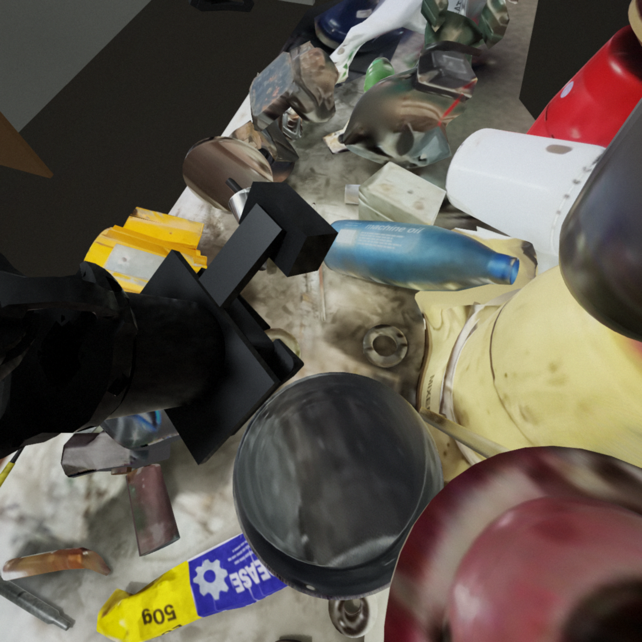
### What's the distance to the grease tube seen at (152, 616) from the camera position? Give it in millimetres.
366 mm

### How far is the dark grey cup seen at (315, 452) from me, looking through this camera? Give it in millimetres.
339 mm

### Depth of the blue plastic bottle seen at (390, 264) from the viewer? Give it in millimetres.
469 mm

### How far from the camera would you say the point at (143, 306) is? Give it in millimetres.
163 mm

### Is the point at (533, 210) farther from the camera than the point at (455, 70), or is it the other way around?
the point at (455, 70)

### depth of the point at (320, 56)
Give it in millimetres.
467 mm

